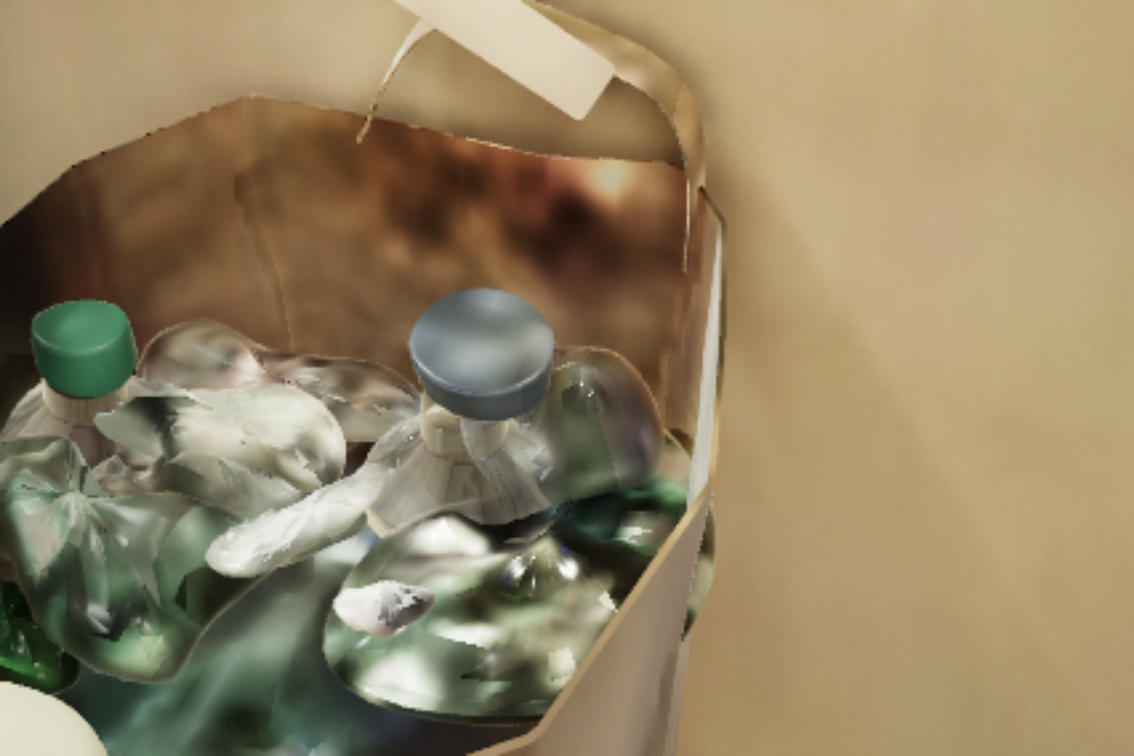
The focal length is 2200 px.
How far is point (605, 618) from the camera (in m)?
0.640
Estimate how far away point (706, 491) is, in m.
0.571
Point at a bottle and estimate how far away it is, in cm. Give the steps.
Position in the image: (509, 448)
Endpoints: (495, 290), (519, 518)
Size in pixels = sqrt((519 - 495)**2 + (518 - 290)**2) = 229 px
Physical size ~ 7.0 cm
Depth = focal length * physical size / size in pixels = 2200 * 7.0 / 229 = 67.2 cm
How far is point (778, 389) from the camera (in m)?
0.736
